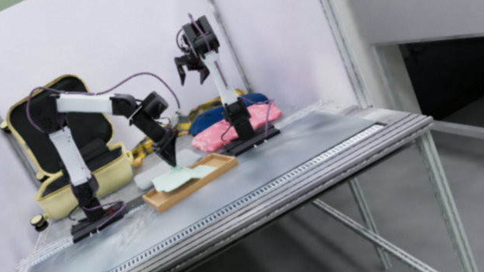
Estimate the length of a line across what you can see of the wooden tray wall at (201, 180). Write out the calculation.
Physical span ≈ 29.0 cm
Opposite edges: (160, 207), (236, 159)
Span in pixels = √((236 − 160)² + (207 − 159)²) = 90 px
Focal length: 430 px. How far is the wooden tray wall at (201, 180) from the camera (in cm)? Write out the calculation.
Distance from the camera = focal length × physical span / span in pixels = 430 × 29.0 / 90 = 138.6 cm
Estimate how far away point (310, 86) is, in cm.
172.2
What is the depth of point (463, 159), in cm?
226.8
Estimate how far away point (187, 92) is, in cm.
232.7
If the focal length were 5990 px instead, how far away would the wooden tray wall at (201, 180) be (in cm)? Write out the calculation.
Distance from the camera = focal length × physical span / span in pixels = 5990 × 29.0 / 90 = 1930.1 cm
